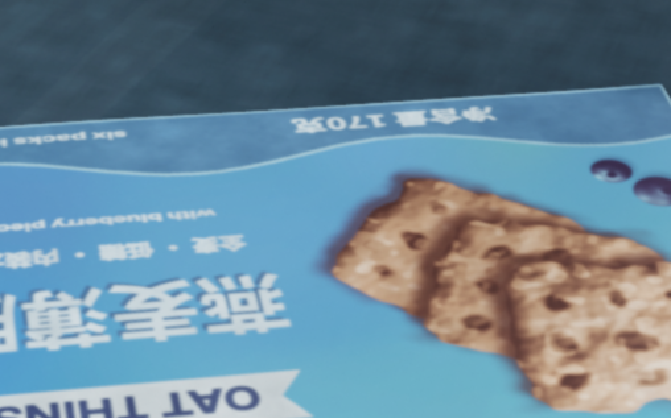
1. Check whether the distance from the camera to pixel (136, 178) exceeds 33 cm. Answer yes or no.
Yes
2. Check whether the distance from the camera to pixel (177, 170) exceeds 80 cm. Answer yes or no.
No
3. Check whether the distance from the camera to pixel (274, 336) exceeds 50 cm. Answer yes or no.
No
